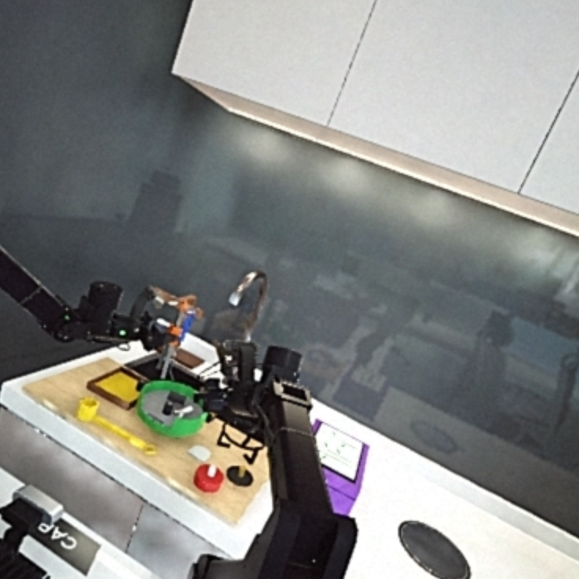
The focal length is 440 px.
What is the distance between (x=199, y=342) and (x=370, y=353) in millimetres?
562

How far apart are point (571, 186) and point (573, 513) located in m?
0.895

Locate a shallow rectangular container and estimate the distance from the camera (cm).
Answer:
(123, 394), 107.5 cm

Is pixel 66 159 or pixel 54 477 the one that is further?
pixel 66 159

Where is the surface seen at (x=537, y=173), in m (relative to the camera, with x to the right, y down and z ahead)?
(0.466, -0.217, 0.850)

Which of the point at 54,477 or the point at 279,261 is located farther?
the point at 279,261

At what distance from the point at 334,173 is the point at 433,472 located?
35.66 inches

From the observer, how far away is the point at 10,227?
1.690 metres

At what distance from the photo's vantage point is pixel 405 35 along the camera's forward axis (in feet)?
2.943

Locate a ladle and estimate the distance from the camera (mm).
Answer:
(84, 411), 927 mm

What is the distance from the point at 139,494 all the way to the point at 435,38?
108.0 centimetres

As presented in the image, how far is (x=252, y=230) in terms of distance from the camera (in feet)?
4.541

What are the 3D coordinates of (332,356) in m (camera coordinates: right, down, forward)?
(0.130, 0.203, 1.345)

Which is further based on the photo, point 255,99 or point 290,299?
point 290,299

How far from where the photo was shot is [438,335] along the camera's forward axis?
1246mm

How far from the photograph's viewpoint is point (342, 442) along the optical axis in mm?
1098

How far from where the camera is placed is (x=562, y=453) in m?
1.182

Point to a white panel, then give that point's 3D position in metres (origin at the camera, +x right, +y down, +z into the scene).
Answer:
(339, 460), at (0.113, 0.392, 1.015)

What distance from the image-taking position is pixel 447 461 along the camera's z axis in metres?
1.274

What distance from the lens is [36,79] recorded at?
5.209ft
